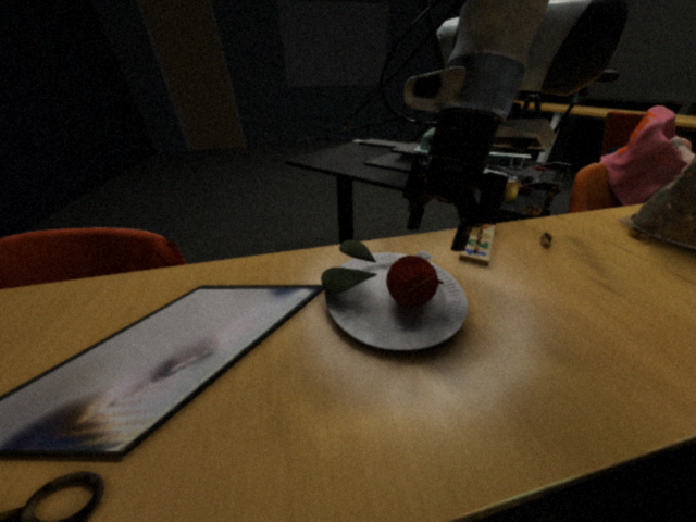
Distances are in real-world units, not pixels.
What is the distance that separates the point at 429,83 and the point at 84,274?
2.503ft

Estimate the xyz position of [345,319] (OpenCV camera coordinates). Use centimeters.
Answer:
(-0.3, 8.7, 38.2)

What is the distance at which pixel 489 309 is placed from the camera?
404 mm

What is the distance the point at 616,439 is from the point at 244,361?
416mm

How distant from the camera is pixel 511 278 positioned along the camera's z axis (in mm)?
463

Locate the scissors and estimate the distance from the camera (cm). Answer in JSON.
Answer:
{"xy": [28, 516], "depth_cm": 22.1}

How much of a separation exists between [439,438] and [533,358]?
172 millimetres

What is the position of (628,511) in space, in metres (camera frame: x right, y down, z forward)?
(0.817, 0.732, 0.739)

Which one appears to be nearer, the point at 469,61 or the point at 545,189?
the point at 469,61

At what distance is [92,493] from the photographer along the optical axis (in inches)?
9.35

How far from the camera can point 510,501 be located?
8.72 inches

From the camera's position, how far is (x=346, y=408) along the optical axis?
0.949ft

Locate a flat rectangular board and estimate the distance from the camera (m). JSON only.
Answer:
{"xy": [193, 331], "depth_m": 0.378}

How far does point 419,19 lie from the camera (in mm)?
298

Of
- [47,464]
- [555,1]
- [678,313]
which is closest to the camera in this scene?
[47,464]

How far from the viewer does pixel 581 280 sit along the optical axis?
45.5 cm

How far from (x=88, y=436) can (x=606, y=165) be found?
1.420 m

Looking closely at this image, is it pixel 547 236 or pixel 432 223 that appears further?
pixel 432 223

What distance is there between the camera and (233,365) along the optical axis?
1.109 feet
